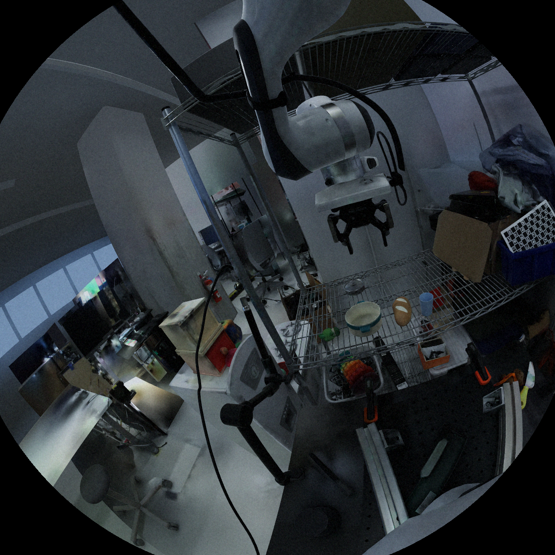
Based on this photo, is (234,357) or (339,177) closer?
(339,177)

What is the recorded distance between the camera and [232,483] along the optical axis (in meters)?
0.824

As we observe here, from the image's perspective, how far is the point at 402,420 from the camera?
31.1 centimetres

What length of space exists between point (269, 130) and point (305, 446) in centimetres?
58.0

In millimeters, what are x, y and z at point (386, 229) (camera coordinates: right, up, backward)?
(238, 104, -415)

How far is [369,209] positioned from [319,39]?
422 millimetres

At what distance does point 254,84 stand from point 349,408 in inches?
23.59

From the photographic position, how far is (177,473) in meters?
0.920

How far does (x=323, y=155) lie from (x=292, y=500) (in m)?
0.608

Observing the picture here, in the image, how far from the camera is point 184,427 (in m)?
1.340

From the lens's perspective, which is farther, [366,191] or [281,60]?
[366,191]

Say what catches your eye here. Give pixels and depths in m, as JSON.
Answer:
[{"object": "white pot", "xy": [361, 319], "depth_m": 0.723}, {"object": "pale grey cloth", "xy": [502, 198], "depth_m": 0.418}, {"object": "wooden box", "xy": [217, 350], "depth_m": 0.595}, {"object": "brown bread loaf", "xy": [405, 317], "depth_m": 0.571}]

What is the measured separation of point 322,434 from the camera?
14.85 inches

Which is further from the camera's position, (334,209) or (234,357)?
(234,357)

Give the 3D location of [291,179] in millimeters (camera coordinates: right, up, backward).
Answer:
(22, 151, -303)

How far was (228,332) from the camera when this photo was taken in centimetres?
68.6

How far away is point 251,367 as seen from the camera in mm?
622

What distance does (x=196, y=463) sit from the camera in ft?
3.282
